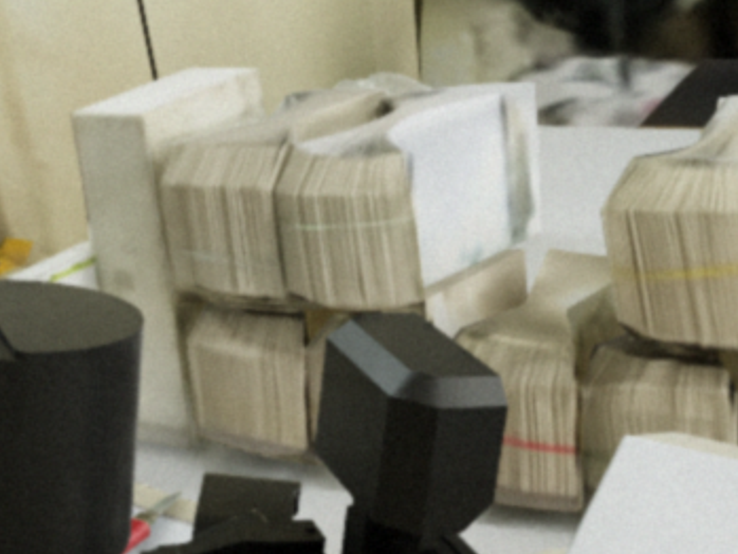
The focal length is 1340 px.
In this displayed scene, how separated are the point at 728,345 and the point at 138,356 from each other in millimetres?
467

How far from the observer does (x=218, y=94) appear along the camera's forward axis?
901mm

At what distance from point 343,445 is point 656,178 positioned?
1.318 ft

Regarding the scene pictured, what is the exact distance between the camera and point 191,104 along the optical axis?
2.872 ft

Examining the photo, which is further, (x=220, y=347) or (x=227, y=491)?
(x=220, y=347)

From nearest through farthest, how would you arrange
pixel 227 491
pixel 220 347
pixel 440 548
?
pixel 440 548 < pixel 227 491 < pixel 220 347

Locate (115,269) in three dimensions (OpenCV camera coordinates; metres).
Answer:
(-0.172, -0.005, 0.897)

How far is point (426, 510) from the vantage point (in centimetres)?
32.1

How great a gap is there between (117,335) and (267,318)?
1.804 ft

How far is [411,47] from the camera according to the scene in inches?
91.88

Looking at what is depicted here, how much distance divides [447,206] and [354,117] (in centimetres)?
9.7

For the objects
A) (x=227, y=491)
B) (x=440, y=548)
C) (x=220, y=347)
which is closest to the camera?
(x=440, y=548)

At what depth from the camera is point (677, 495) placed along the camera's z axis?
0.503 meters

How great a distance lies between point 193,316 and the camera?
897 mm

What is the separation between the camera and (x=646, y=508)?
48.8cm

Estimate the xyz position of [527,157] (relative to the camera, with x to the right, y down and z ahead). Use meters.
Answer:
(0.106, -0.080, 0.912)

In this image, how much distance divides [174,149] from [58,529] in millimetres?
560

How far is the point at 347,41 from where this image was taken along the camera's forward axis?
2.269 meters

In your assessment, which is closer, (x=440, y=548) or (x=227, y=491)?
(x=440, y=548)

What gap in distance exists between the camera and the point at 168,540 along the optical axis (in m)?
0.694

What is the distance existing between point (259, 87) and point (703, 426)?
1.309 feet

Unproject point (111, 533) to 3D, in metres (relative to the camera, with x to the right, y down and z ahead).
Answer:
(-0.059, 0.059, 0.304)
